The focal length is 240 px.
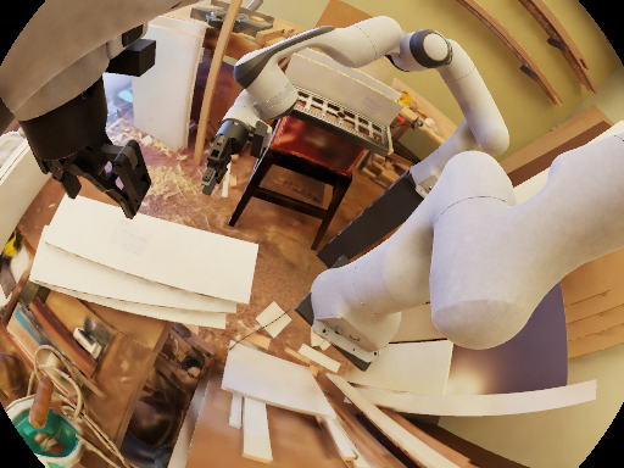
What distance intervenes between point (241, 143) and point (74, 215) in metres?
0.397

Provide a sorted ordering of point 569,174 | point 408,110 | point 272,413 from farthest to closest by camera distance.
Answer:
1. point 408,110
2. point 272,413
3. point 569,174

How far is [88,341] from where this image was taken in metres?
0.287

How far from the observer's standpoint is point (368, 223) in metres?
1.067

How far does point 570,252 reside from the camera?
121 millimetres

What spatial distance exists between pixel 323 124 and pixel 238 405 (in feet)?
3.101

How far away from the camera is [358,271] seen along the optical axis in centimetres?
36.4

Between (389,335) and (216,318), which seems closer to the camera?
(216,318)

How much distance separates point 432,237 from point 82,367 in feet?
1.953

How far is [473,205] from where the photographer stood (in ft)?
0.649

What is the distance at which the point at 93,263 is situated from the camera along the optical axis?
311 millimetres

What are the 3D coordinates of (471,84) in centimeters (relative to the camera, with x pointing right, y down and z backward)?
(42.9, -40.2, -47.3)

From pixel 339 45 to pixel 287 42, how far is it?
11.6cm

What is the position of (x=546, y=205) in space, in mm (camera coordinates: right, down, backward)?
(192, -23, -133)

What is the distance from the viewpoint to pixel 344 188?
1.076 meters

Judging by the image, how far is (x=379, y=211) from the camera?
989mm

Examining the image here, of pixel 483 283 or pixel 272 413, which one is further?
pixel 272 413
